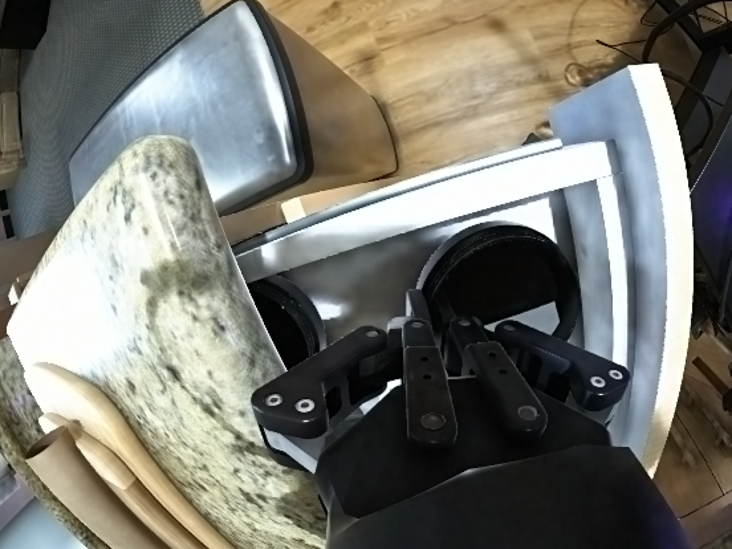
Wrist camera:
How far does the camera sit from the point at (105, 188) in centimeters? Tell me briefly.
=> Roughly 9.8 cm from the viewpoint.
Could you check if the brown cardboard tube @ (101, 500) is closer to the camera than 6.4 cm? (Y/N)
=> N
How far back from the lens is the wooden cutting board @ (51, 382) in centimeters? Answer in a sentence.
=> The camera is 16.8 cm from the wooden cutting board @ (51, 382).
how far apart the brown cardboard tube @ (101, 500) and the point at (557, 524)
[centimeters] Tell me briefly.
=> Around 30.5 cm, point to point.
